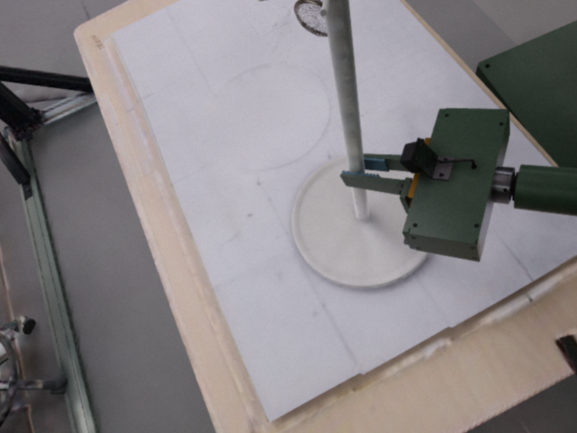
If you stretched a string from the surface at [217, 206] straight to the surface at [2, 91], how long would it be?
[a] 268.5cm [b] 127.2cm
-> [b]
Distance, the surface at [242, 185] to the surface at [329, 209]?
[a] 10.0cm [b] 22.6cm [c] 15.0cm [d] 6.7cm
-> [c]
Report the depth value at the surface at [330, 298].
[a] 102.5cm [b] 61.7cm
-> [b]
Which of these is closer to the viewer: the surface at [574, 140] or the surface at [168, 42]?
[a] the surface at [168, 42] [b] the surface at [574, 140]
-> [a]
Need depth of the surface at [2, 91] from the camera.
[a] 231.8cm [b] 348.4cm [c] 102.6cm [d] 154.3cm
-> [d]
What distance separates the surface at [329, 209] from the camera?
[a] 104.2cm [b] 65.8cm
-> [b]
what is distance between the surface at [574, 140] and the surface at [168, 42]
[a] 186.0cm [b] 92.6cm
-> [b]
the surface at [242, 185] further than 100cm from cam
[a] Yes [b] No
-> [b]
